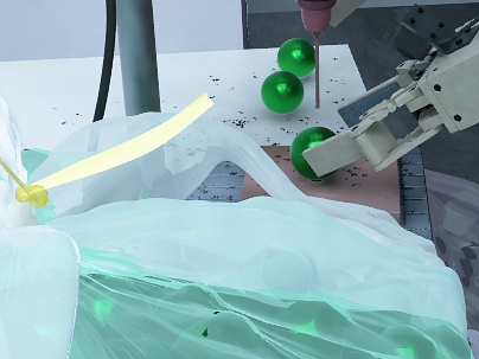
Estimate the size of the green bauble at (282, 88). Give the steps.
Real span ~ 3.8 cm
Opposite edges: (282, 71), (282, 114)
Span in pixels = 114 - 71 = 43 px
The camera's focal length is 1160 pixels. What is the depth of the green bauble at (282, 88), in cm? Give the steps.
Distance from the camera = focal length * real span / span in pixels = 1160 * 3.8 / 43 = 102.5 cm
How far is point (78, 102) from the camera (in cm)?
105.7
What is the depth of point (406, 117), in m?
2.71
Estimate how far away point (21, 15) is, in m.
2.02
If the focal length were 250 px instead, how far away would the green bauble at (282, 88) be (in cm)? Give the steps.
Distance from the camera = focal length * real span / span in pixels = 250 * 3.8 / 43 = 22.1 cm
